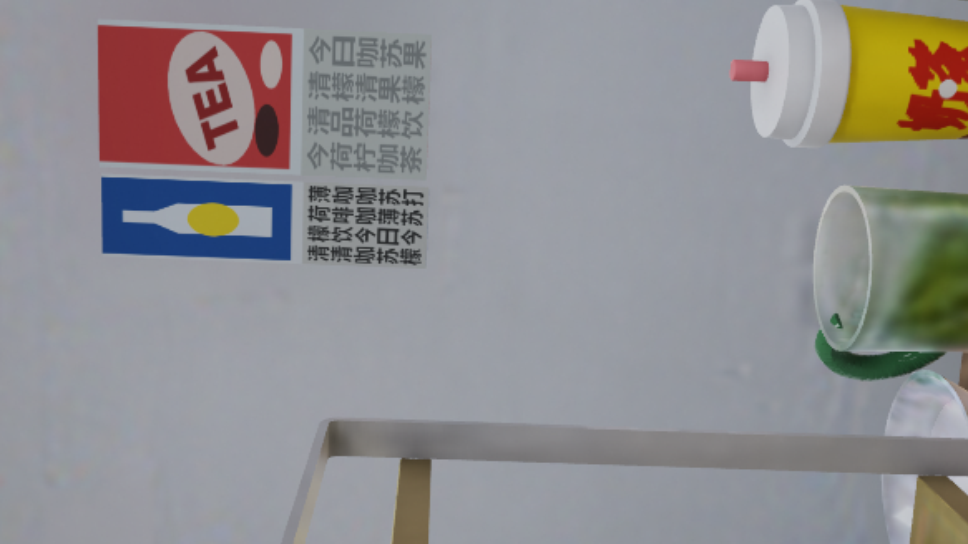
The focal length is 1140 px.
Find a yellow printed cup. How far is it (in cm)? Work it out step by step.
Position in the image: (907, 57)
Endpoints: (939, 139), (951, 19)
Size in pixels = sqrt((951 - 939)**2 + (139 - 19)**2) = 121 px
Physical size ~ 6.6 cm
Distance from the camera = focal length * physical size / size in pixels = 1140 * 6.6 / 121 = 62.2 cm
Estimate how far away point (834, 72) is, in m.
0.61
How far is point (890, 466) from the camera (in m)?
0.39
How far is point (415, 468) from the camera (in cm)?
37.1
